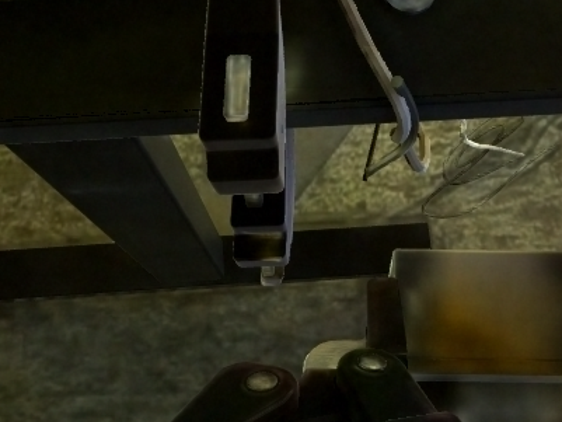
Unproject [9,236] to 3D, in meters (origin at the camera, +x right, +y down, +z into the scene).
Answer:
(-0.362, 0.032, 0.994)

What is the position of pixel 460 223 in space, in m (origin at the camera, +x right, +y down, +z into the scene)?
(0.246, 0.017, 0.977)

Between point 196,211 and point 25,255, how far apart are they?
335 millimetres

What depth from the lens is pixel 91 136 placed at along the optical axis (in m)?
0.256

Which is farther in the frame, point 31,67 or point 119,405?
point 119,405

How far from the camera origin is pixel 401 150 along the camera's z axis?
0.883 ft

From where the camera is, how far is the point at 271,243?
28.3 centimetres

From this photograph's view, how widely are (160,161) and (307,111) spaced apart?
29.2 cm

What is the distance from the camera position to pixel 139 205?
580mm

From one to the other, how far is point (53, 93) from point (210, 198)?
754 millimetres

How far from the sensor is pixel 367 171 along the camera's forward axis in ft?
0.969

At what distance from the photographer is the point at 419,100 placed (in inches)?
9.45

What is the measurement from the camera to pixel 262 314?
0.955 m

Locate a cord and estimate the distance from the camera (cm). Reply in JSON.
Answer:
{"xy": [360, 37], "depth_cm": 22.3}

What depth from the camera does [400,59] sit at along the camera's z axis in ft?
0.800

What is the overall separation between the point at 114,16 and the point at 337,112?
0.277ft
